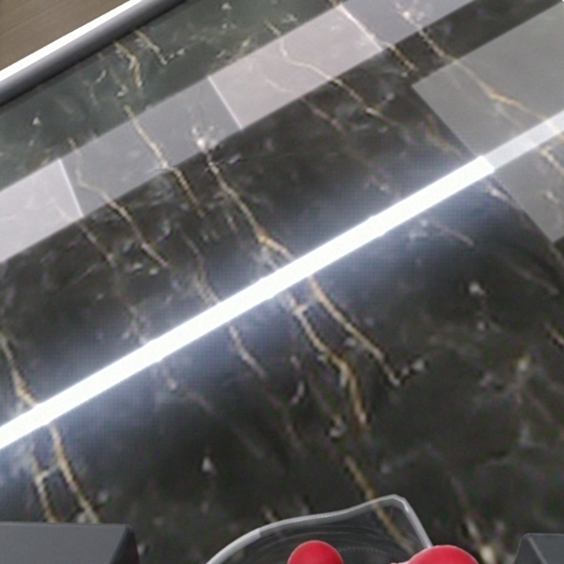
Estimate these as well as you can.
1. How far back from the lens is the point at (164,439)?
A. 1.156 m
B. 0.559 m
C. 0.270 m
C.
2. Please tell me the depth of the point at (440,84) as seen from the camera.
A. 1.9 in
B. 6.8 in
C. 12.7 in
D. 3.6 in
C.
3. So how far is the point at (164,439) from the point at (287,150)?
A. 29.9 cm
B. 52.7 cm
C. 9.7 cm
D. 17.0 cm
D.
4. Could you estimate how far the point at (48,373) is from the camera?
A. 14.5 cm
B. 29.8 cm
B.
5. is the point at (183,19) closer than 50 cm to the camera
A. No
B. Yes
B.
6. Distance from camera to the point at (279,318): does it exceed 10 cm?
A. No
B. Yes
B.
